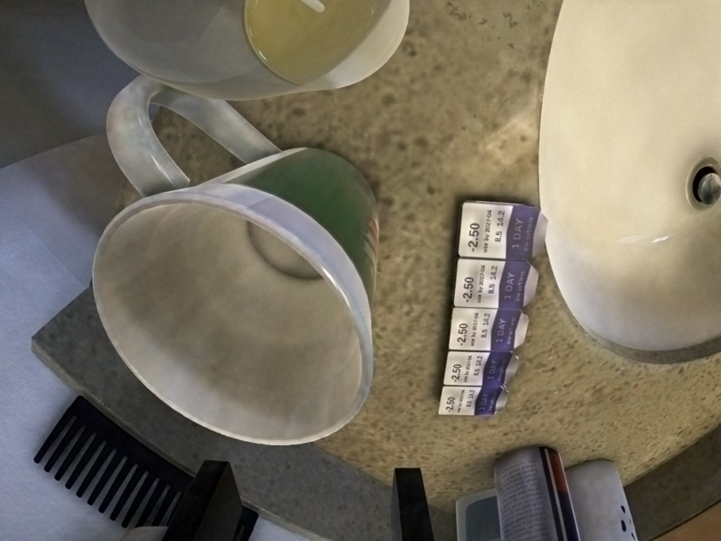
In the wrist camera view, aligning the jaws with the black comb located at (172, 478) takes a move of 11.3 cm to the left and 10.1 cm down.
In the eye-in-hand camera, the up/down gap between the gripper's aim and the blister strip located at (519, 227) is 6.1 cm up.
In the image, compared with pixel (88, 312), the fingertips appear lower.
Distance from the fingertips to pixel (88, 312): 23.0 cm.
